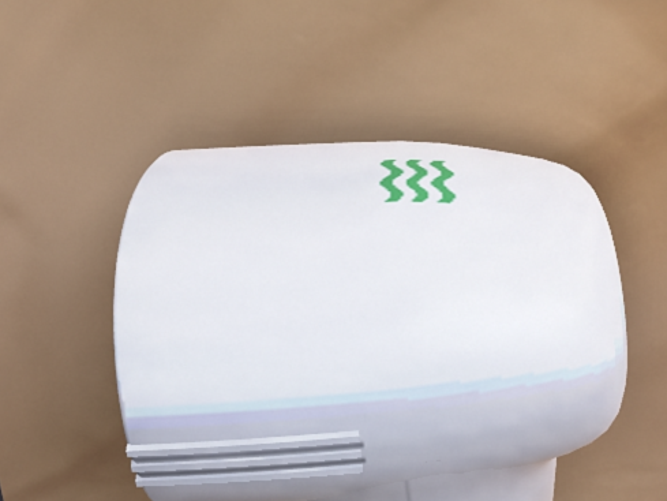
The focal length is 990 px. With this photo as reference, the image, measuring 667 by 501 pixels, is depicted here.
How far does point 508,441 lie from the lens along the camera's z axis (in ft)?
0.341

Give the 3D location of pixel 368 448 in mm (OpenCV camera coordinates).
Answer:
(4, 21, 103)

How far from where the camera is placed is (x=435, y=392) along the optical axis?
100 millimetres

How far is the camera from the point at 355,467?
0.104 metres

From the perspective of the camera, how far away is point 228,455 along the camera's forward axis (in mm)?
103

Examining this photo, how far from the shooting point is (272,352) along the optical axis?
10.1 cm

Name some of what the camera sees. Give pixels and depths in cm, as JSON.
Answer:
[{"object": "white plug", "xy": [424, 303], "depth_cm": 10.1}]

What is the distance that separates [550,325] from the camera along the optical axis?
102 mm

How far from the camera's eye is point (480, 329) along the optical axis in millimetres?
101

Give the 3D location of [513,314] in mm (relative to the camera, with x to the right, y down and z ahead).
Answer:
(18, 7, 102)

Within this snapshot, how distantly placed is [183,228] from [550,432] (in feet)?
0.148

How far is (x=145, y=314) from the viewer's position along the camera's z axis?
103 mm
